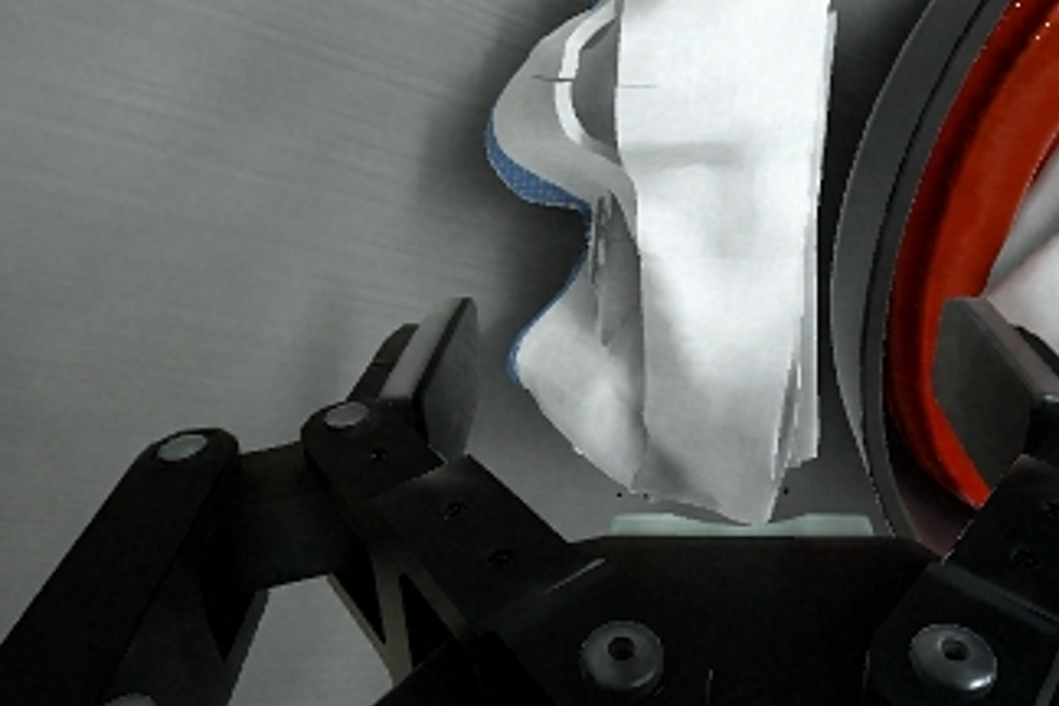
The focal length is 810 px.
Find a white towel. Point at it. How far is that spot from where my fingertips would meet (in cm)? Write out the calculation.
Where the fingertips would meet: pixel (702, 311), depth ≈ 16.5 cm
White towel: pixel (727, 370), depth ≈ 18.2 cm
Forward = object depth - fingertip depth = 18.2 - 16.5 = 1.7 cm
Right of the fingertips ≈ 0.7 cm
Down from the fingertips ≈ 1.5 cm
Distance = sqrt(forward^2 + right^2 + down^2) = sqrt(1.7^2 + 0.7^2 + 1.5^2) = 2.4 cm
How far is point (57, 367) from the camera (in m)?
0.203
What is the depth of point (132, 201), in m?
0.197
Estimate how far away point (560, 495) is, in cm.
27.5
